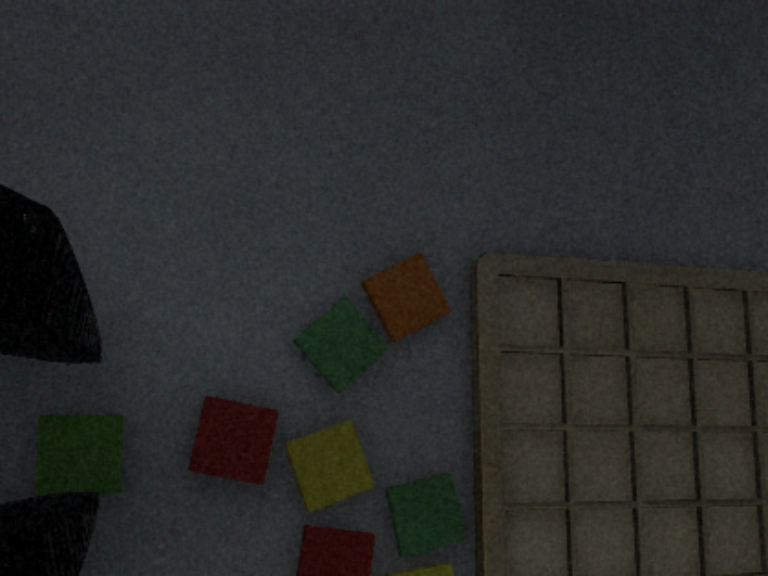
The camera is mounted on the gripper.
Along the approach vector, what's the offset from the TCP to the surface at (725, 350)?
Approx. 13.2 centimeters
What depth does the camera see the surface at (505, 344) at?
Approx. 28.1 centimeters
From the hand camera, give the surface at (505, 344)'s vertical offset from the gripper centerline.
Up by 3.0 centimeters
